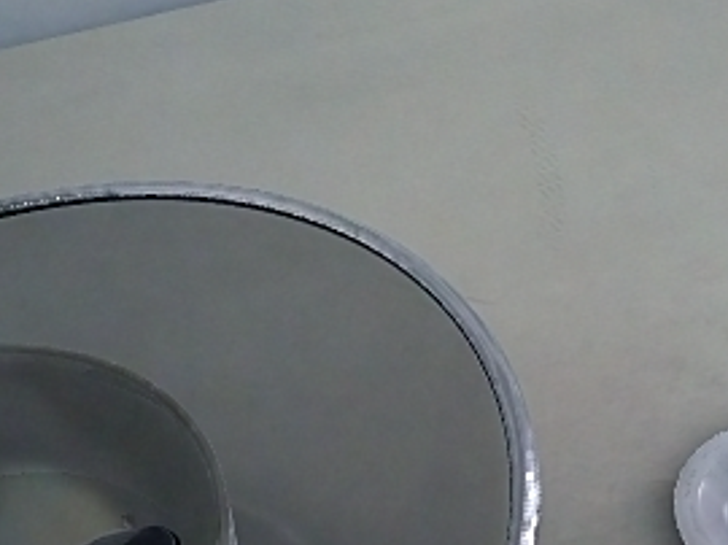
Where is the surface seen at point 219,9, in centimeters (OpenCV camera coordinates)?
(-6.5, -12.3, 56.1)

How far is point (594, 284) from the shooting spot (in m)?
0.398

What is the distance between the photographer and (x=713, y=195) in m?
0.426

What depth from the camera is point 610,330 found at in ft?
1.248

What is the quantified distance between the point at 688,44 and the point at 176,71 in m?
0.228

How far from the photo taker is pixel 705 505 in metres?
0.311

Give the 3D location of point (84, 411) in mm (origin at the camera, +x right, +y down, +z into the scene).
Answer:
(-71, 36, 308)

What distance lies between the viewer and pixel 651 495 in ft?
1.078

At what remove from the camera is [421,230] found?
0.429m

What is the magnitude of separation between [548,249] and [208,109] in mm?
168

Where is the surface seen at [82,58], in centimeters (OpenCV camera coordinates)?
(-12.2, -9.4, 54.0)

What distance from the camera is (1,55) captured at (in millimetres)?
547

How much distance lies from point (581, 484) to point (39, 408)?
0.153 meters

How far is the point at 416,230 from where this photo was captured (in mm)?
429

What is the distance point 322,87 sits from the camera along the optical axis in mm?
505
